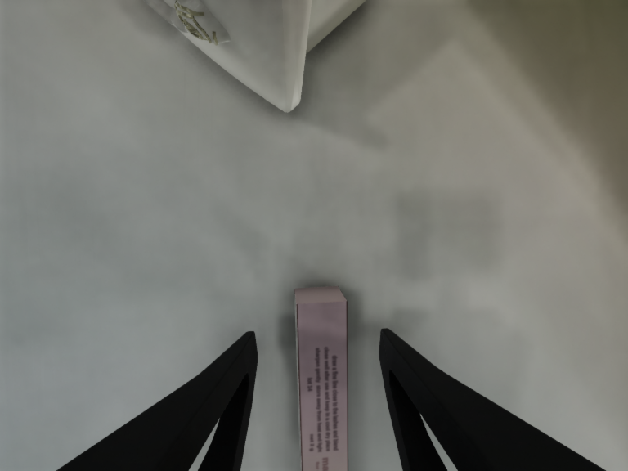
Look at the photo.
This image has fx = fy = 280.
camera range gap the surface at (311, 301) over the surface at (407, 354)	1.2 inches.
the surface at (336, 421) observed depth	4.7 inches.
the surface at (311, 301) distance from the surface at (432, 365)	2.0 inches.
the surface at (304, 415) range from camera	4.7 inches.
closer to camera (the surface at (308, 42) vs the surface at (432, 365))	The surface at (432, 365).
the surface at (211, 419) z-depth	2.6 inches.
